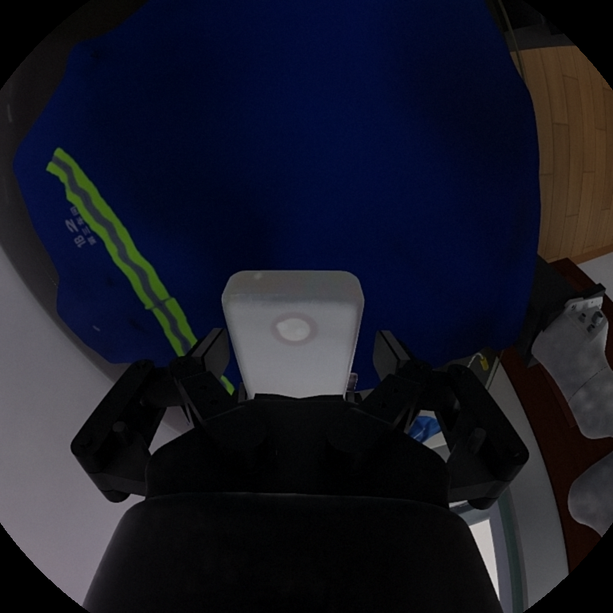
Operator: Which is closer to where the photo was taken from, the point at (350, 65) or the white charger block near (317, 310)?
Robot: the white charger block near (317, 310)
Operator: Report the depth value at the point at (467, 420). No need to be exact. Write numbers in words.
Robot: seven centimetres
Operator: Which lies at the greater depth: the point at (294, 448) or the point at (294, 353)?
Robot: the point at (294, 353)
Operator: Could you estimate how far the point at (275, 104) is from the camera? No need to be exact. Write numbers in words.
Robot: eighteen centimetres
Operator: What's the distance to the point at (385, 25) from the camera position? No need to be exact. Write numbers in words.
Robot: twelve centimetres
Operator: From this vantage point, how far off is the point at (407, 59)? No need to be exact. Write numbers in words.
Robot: fourteen centimetres
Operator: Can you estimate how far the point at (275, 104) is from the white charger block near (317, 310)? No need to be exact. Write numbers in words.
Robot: nineteen centimetres
